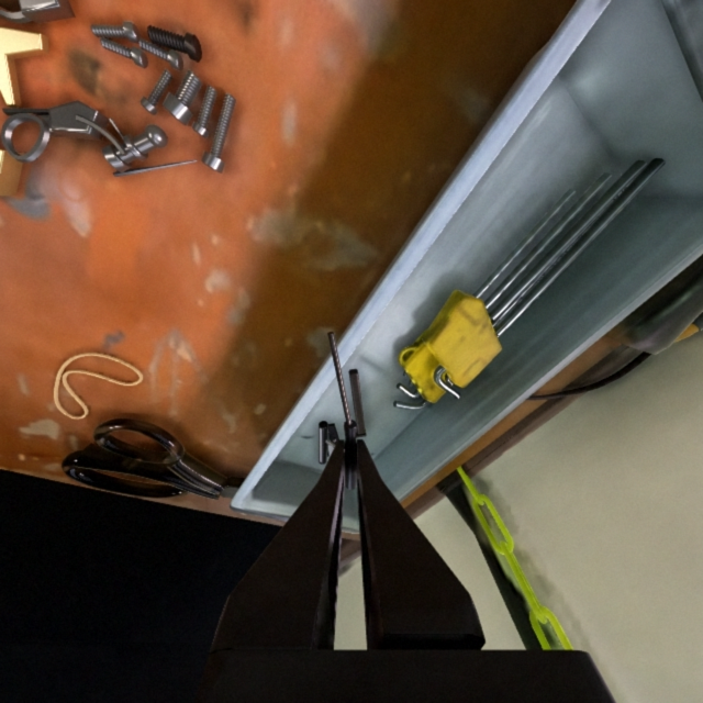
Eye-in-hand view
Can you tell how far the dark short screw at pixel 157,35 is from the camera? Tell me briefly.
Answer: I'd say 9.2 cm.
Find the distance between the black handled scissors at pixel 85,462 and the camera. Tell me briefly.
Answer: Somewhere near 18.8 cm.
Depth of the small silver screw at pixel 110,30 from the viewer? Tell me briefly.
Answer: Looks like 9.2 cm.
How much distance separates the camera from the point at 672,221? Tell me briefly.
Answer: The point at 672,221 sits about 12.5 cm away.
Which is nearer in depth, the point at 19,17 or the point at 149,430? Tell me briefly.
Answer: The point at 19,17 is the nearer one.
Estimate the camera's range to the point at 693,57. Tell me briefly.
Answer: 8.0 cm.
